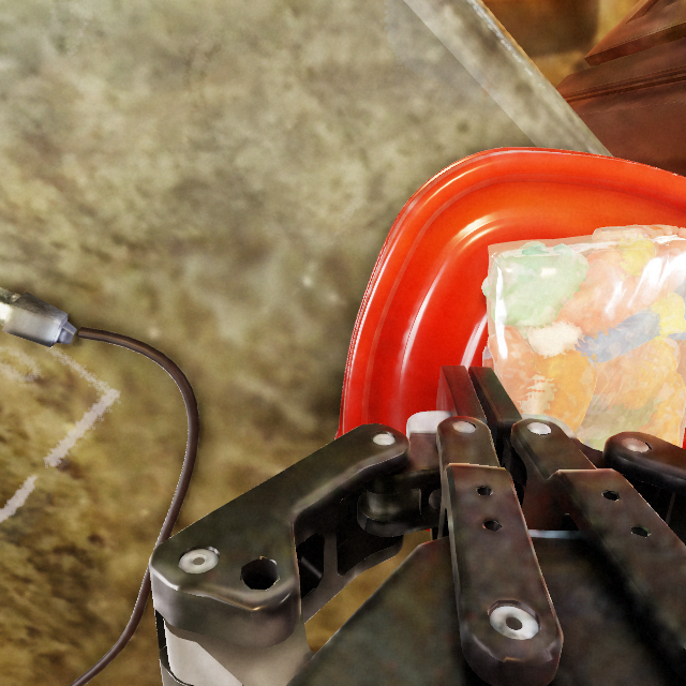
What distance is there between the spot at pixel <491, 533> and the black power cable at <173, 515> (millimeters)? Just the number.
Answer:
185
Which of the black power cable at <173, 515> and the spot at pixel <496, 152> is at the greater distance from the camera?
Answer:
black power cable at <173, 515>
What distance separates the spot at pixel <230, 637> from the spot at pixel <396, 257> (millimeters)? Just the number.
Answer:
137
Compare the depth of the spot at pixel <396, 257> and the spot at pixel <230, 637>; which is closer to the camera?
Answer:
spot at pixel <230, 637>
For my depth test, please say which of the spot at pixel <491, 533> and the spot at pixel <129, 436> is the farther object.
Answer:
spot at pixel <129, 436>
